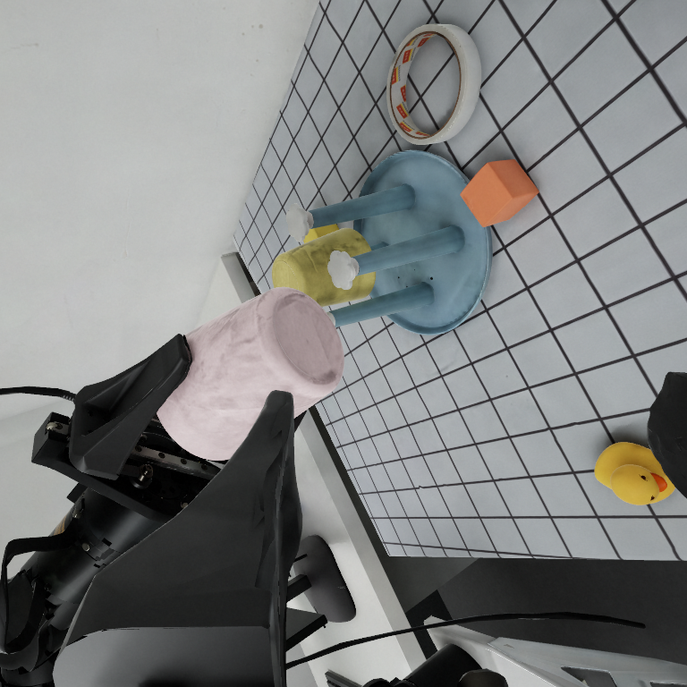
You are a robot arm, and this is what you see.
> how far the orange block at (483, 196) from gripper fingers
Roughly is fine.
About 0.29 metres.
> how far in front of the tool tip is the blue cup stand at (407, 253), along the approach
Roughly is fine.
About 0.29 metres.
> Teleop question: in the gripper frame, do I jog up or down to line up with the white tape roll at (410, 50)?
Up.
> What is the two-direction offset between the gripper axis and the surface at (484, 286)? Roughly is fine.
Right: 0.12 metres / down: 0.07 metres.
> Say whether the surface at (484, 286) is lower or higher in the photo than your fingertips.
Higher.
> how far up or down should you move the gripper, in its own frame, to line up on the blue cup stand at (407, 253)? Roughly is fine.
Down: 0.04 metres.
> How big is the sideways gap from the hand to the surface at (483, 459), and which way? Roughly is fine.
Right: 0.15 metres.
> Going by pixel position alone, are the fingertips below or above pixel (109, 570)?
Above.
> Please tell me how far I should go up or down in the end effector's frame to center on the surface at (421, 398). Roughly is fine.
Down: 0.23 metres.
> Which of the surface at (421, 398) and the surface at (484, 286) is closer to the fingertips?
The surface at (484, 286).
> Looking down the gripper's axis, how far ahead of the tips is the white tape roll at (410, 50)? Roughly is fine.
About 0.38 metres.
